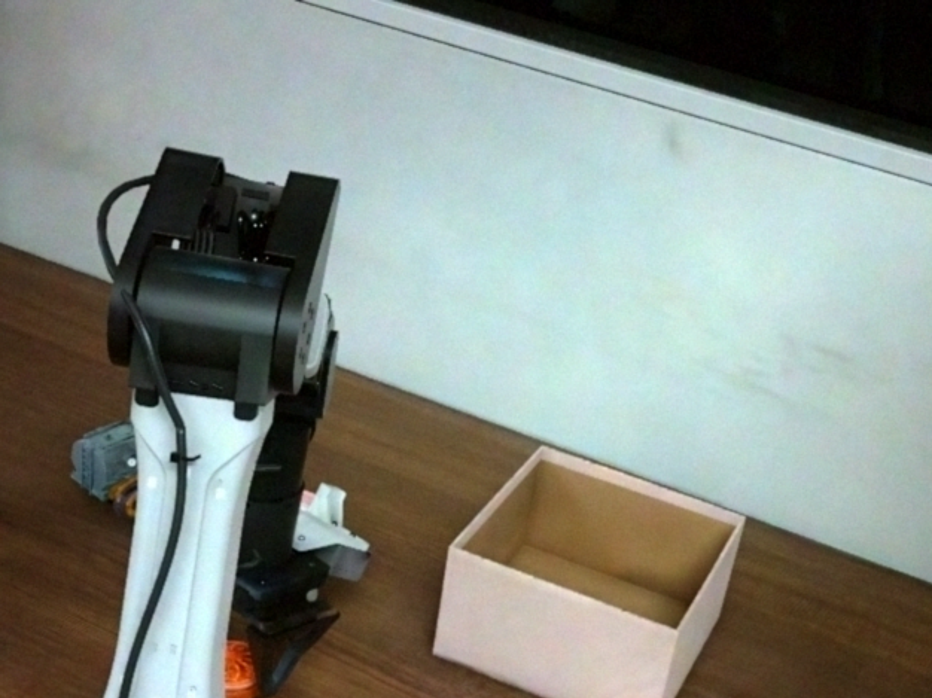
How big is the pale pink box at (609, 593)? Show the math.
Physical size ≈ 21.7 cm
Edges: (460, 535), (710, 632)
Size in pixels = sqrt((710 - 460)^2 + (632 - 535)^2) = 268 px
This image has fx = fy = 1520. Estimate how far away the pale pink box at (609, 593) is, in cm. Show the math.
Distance from the camera = focal length * physical size / size in pixels = 1520 * 21.7 / 268 = 123.1 cm
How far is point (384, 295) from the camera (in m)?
1.510
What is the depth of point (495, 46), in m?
1.361
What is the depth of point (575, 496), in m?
1.294
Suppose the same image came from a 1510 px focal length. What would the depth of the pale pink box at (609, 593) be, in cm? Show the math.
Distance from the camera = focal length * physical size / size in pixels = 1510 * 21.7 / 268 = 122.3 cm
